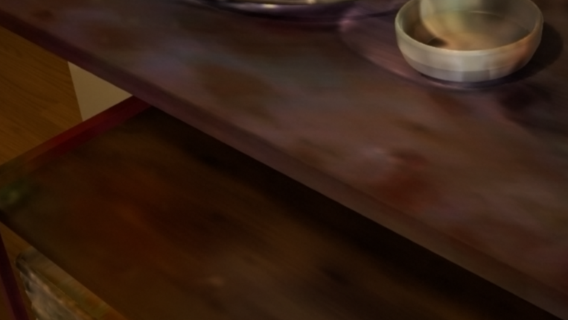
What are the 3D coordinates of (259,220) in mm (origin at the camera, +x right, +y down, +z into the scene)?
(-25, 60, 1033)

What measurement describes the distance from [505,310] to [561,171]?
37.7cm

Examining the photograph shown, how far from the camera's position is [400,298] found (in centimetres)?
91.9

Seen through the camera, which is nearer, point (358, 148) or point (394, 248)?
point (358, 148)

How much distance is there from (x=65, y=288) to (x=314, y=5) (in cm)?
59.9

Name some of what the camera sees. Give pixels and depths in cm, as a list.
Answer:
- small bowl (450, 16): 67.1 cm

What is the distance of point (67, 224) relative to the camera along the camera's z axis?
106.2 cm

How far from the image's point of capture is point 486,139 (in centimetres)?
57.1

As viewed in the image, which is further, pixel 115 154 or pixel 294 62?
pixel 115 154

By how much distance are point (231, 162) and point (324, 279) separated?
8.72 inches

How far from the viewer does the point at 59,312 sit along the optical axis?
110.3cm

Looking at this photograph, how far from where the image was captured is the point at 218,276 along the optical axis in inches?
38.23

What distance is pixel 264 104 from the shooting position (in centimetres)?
63.0

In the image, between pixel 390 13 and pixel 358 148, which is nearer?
pixel 358 148

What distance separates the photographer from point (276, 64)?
669mm

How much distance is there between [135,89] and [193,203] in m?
0.395

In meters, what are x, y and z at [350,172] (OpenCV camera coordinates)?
(0.036, 0.007, 0.560)

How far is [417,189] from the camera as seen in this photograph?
1.774 feet
